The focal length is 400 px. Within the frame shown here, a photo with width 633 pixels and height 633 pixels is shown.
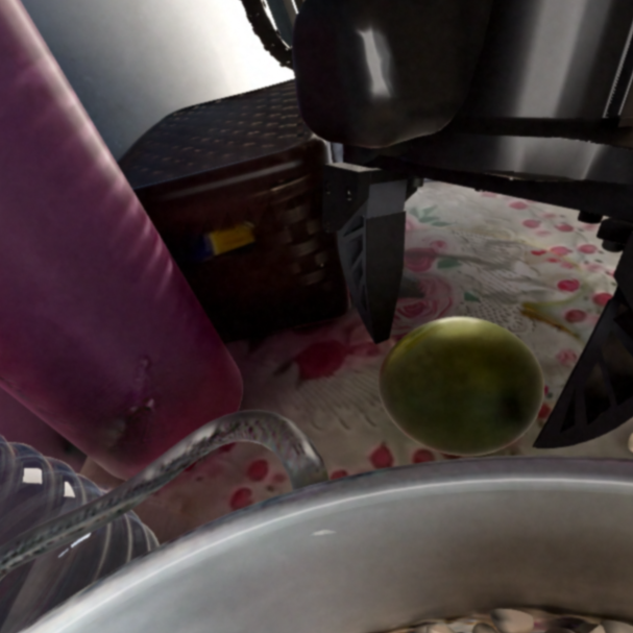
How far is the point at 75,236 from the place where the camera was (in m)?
0.145

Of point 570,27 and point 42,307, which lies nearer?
point 570,27

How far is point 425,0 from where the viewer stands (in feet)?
0.254

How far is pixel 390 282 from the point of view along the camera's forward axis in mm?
203

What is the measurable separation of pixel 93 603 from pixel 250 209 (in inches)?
7.45

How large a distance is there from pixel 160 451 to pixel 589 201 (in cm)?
21.0

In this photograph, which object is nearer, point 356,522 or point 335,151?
point 356,522

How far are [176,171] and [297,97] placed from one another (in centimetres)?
16.4

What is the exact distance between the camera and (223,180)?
0.213 metres

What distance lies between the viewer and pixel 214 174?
8.42 inches

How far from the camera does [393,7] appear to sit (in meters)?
0.074

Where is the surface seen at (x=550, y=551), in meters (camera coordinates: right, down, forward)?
(0.046, 0.046, 0.077)

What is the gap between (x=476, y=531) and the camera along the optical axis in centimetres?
7.7

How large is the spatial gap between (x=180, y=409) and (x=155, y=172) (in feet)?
0.474

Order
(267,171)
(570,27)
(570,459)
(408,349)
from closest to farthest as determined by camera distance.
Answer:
(570,459) → (570,27) → (408,349) → (267,171)

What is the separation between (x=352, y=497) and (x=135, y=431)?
0.154 metres

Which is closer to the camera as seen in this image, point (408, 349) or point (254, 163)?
point (408, 349)

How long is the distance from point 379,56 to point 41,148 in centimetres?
11.7

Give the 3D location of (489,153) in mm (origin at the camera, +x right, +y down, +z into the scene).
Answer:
(46, -44, 105)

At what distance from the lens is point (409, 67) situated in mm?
79

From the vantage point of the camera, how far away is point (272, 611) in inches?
3.45

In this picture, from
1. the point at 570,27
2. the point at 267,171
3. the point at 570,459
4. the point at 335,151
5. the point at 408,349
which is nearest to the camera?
the point at 570,459

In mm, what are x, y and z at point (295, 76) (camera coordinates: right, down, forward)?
(-5, -56, 92)
